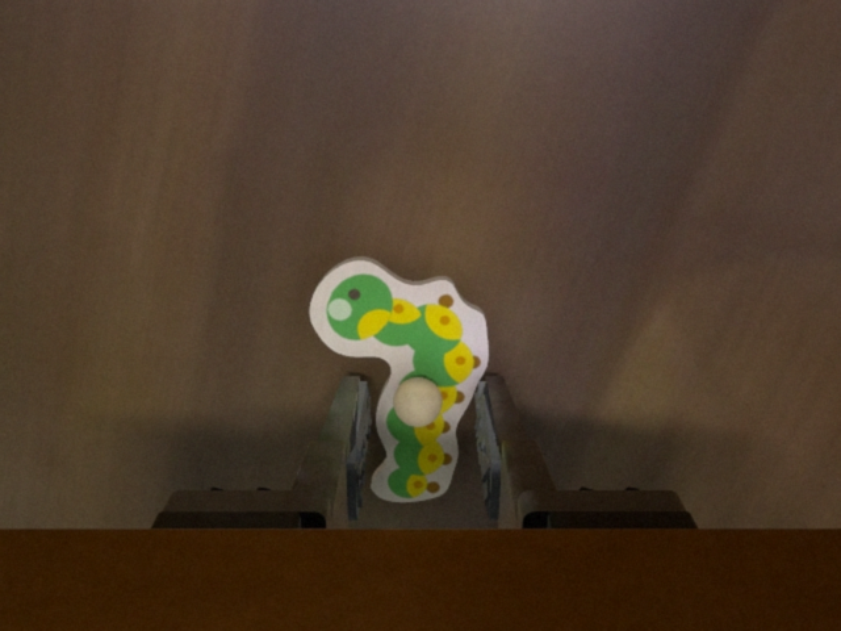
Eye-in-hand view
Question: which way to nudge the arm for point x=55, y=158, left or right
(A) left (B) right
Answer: A

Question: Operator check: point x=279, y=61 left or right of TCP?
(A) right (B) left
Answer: B

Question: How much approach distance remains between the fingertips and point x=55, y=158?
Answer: 0.4 in

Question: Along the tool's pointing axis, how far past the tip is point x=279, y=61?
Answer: 0.4 in

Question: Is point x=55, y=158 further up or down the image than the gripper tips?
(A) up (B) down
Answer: A

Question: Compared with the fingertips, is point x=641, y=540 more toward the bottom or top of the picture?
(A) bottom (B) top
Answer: A

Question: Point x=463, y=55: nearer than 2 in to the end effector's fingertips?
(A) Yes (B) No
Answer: B

